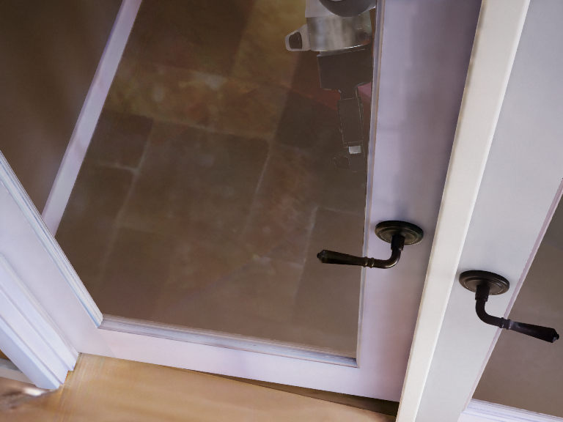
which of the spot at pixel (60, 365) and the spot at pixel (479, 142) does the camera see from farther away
The spot at pixel (60, 365)

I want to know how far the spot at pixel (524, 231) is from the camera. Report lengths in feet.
4.0 ft

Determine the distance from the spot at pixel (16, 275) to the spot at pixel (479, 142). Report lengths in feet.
3.6 ft

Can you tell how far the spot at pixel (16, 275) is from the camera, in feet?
6.1 ft

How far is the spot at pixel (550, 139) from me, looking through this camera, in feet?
3.3 ft

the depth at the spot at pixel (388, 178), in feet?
4.2 ft

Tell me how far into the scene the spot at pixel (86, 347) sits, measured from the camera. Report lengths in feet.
7.4 ft

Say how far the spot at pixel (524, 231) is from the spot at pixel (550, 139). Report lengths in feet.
0.7 ft

